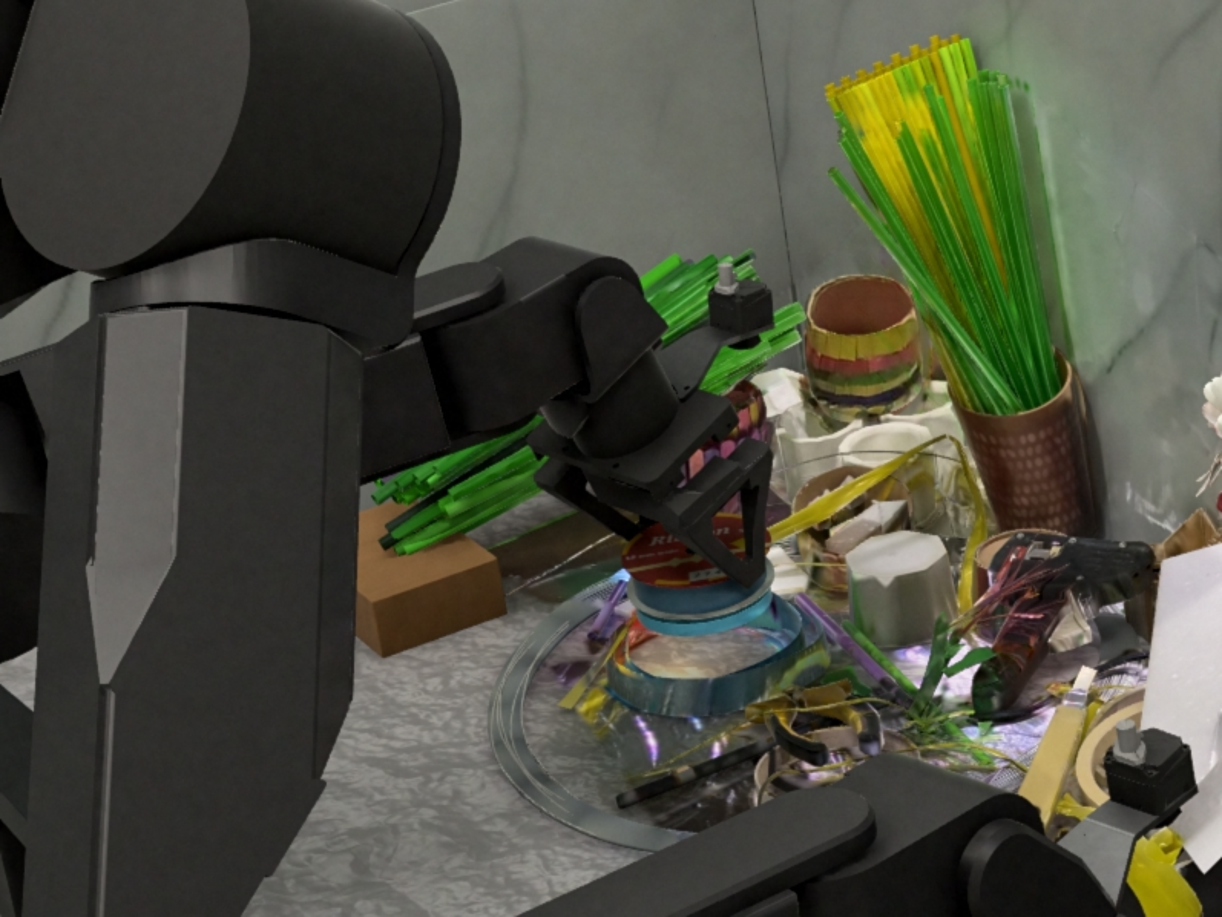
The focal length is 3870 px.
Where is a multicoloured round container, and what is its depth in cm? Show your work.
Location: (859, 381)
Edge pixels: (859, 274), (867, 423)
Span in pixels = √((867 - 859)² + (423 - 274)²) = 149 px
True span ≈ 9.0 cm
Distance = focal length × true span / span in pixels = 3870 × 9.0 / 149 = 233.8 cm
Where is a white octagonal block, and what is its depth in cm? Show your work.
Location: (920, 583)
Edge pixels: (847, 599), (952, 578)
Span in pixels = √((952 - 847)² + (599 - 578)²) = 107 px
True span ≈ 5.8 cm
Distance = focal length × true span / span in pixels = 3870 × 5.8 / 107 = 209.8 cm
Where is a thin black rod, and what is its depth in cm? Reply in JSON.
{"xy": [753, 752], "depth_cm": 199.4}
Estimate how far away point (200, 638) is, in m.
1.213
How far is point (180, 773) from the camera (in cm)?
119.8
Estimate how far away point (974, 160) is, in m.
2.152
